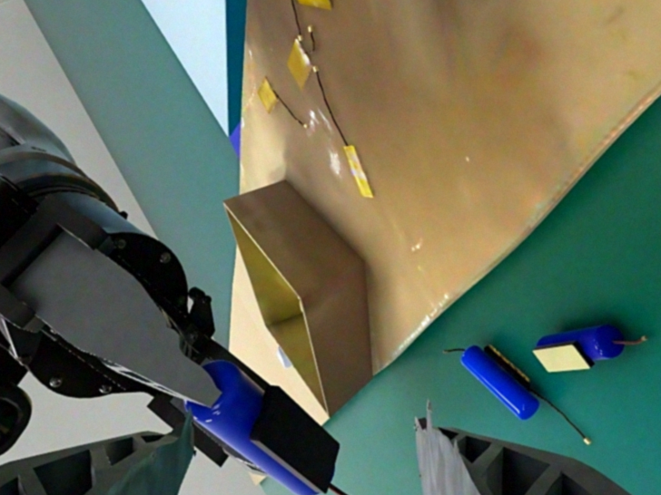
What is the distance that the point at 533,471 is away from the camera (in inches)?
3.66

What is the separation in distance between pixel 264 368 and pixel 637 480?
3.291 ft

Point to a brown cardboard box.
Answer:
[291,229]

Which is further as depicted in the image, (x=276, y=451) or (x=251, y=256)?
(x=251, y=256)

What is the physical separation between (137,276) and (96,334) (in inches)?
2.73

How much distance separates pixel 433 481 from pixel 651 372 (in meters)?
0.31

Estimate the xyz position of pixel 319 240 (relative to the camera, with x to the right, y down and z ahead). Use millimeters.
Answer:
(-10, -6, 633)

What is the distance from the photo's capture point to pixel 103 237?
0.698 ft

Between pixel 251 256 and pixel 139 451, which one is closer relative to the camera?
pixel 139 451

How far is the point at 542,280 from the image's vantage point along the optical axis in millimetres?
422

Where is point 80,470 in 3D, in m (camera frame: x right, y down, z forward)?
(-0.034, 0.030, 0.098)

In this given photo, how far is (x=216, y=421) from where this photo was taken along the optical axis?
0.612 ft

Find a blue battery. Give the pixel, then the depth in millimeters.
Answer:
[491, 371], 501 millimeters

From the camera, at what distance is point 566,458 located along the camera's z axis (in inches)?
3.51

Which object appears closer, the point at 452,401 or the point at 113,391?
the point at 113,391

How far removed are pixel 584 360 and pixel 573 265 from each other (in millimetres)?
51

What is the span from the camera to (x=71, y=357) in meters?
0.27

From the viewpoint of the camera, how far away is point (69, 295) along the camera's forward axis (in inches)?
8.11

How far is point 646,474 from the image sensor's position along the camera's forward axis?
419 mm
